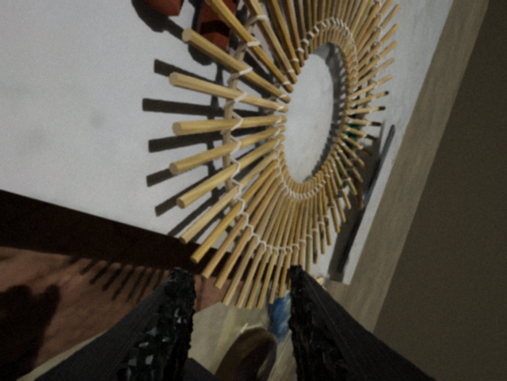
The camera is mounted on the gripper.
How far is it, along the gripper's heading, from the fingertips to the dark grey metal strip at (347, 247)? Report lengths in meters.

About 0.320 meters.

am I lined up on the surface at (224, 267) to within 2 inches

No.

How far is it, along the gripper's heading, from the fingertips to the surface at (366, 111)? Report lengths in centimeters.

26.3 centimeters ahead.

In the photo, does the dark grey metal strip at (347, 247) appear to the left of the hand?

No.

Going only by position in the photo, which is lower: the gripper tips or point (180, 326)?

In the photo, point (180, 326) appears lower than the gripper tips.

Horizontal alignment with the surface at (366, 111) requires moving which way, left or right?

Right, no doubt.

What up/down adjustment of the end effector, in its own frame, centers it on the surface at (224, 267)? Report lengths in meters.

For the arm to point straight at the surface at (224, 267), its up/down shift in gripper coordinates is 0.062 meters down.

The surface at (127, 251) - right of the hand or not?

No.

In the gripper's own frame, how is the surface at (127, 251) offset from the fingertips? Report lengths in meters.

In the end effector's own frame, reaching the surface at (127, 251) takes a move of 0.132 meters to the left, 0.147 meters down and 0.207 meters forward.

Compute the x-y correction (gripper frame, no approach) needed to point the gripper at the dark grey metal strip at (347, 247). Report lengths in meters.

You'd move 0.155 meters to the right and 0.231 meters down.

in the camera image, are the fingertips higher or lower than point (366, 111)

The fingertips are lower in the camera image.

